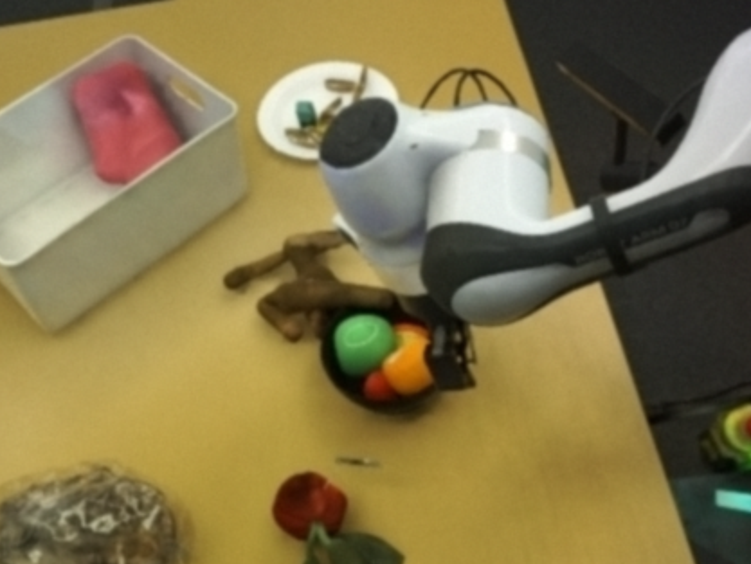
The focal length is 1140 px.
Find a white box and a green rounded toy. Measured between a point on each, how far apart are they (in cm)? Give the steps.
White box: pixel (60, 218), depth ≈ 171.2 cm
Green rounded toy: pixel (371, 334), depth ≈ 139.8 cm
Gap in the image plane ≈ 49.6 cm
Depth gap = 171.2 - 139.8 = 31.4 cm
Straight-line distance = √(gap in the image plane² + depth gap²) = √(49.6² + 31.4²) = 58.7 cm
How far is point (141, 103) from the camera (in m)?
1.68
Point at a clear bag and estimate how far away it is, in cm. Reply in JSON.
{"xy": [78, 546], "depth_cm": 122.4}
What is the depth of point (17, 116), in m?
1.65
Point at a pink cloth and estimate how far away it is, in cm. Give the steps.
Position in the image: (125, 118)
Opposite edges: (90, 139), (158, 103)
Size in the image = √((158 - 90)² + (139 - 103)²) = 77 px
Actual size ≈ 11.7 cm
Depth = focal length × actual size / size in the image = 1140 × 11.7 / 77 = 173.2 cm
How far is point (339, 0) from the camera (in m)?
1.98
